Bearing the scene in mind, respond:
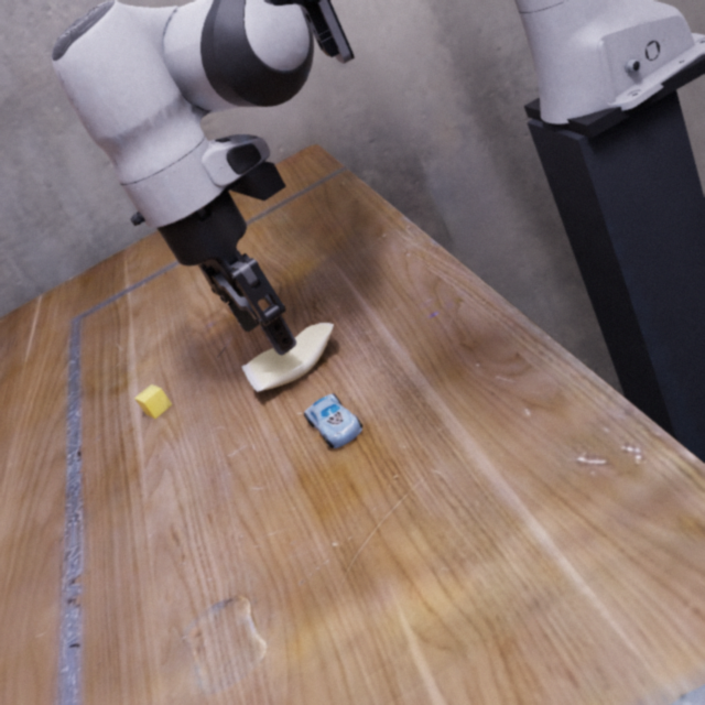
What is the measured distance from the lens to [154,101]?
714 mm

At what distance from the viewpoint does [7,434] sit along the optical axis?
1077mm

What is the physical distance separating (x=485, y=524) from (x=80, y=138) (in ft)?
3.691

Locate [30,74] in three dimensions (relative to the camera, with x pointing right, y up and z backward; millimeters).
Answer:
(-524, 452, -1384)

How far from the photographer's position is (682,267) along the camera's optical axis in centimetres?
116.2

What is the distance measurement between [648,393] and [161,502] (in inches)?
31.84

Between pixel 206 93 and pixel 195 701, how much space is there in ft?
1.595

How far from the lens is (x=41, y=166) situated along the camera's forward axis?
1.442m

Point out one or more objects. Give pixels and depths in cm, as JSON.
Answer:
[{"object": "toy car", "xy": [338, 427], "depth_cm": 73.3}, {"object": "yellow block", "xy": [150, 398], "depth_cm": 92.3}]

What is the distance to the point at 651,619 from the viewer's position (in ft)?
1.548

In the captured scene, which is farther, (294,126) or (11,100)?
(294,126)

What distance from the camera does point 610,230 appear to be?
110.8cm

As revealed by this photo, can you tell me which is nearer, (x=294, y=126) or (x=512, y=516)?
(x=512, y=516)

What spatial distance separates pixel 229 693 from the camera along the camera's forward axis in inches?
22.19

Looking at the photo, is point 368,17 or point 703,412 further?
point 368,17

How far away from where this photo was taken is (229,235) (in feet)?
2.567

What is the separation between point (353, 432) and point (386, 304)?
0.722 ft

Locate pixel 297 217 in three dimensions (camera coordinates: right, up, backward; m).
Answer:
(-0.080, 0.199, -1.255)
